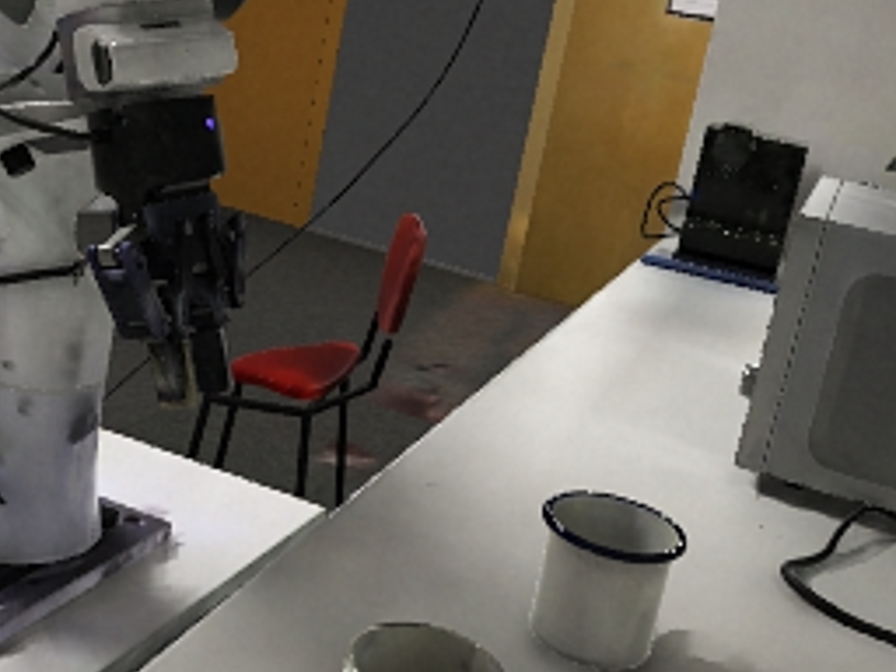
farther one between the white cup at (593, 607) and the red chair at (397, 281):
The red chair
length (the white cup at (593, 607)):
0.4 feet
